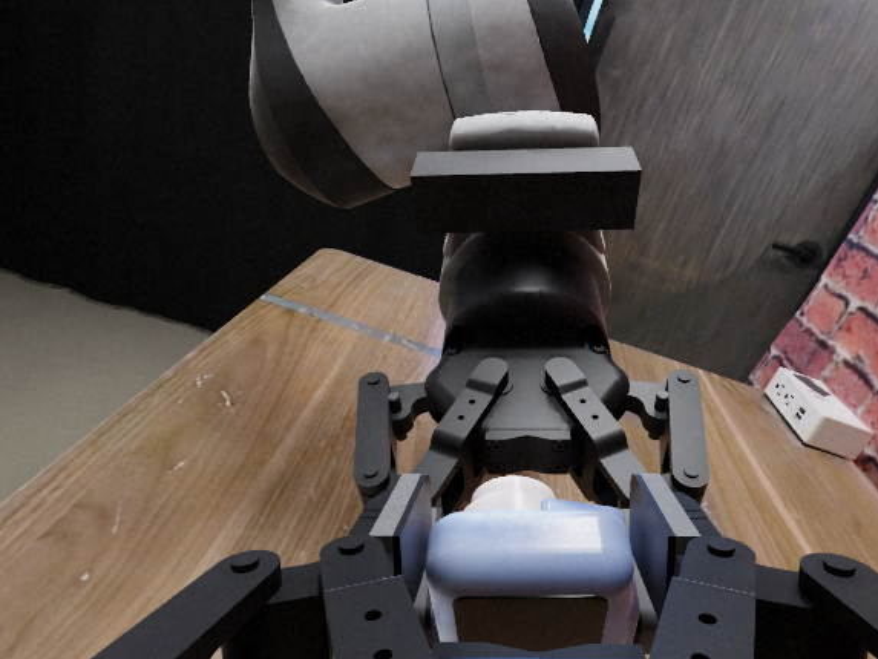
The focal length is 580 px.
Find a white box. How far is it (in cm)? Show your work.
Pixel: (794, 396)
Endpoints: (773, 377), (858, 455)
Apparent span = √((858 - 773)² + (455 - 377)²) = 115 px
Real span ≈ 15.0 cm
Distance from the camera = focal length · real span / apparent span = 580 · 15.0 / 115 = 75.7 cm
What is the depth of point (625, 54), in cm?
172.8
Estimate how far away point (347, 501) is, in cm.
38.8
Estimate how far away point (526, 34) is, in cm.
26.5
